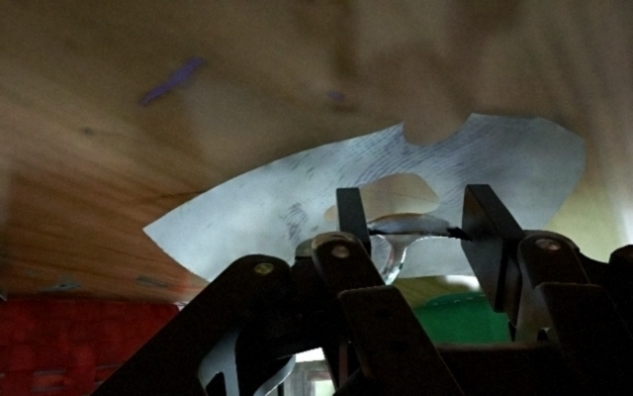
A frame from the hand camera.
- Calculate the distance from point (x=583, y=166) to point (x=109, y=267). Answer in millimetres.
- 223 mm.
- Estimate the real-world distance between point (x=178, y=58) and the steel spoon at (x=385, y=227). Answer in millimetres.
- 70 mm.
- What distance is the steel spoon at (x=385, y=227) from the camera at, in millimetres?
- 152 mm.
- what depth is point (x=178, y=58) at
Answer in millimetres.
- 124 mm.
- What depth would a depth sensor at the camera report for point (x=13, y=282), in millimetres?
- 301 mm.
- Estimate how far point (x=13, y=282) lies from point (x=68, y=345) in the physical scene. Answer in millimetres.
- 50 mm.
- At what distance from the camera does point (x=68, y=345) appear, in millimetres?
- 322 mm.
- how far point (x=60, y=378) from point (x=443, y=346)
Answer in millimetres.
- 285 mm.
